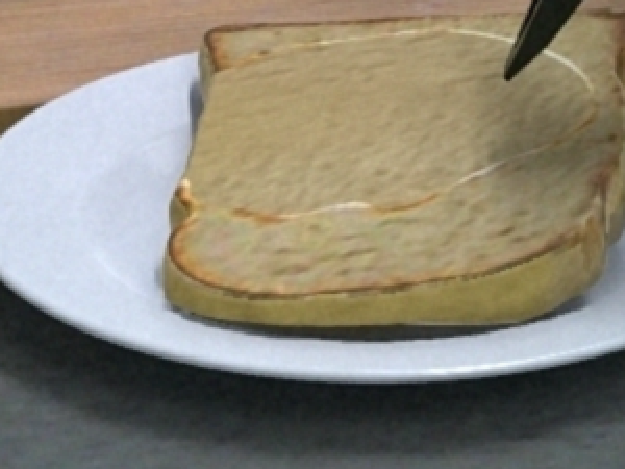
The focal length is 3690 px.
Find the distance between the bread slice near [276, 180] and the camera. 900mm.
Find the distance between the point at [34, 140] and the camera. 946mm.
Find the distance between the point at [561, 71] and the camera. 939mm.
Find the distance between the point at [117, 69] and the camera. 1002mm.
